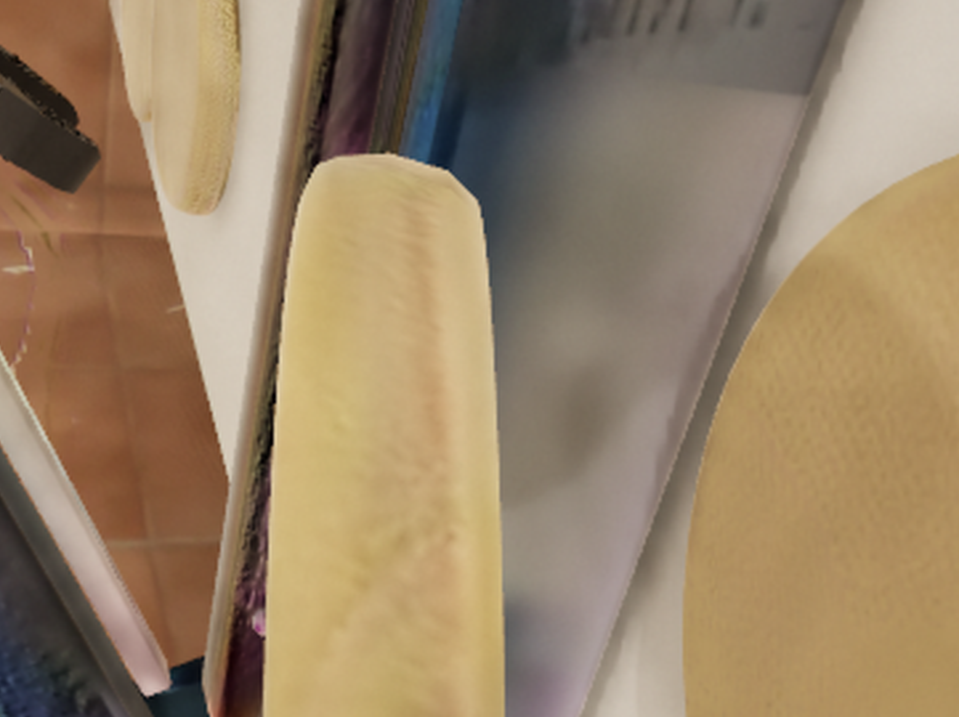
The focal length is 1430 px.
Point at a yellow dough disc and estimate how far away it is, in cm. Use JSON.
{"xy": [346, 527], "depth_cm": 10.9}
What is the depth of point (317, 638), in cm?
10.7
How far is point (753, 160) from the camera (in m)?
0.25
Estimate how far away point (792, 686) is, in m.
0.23
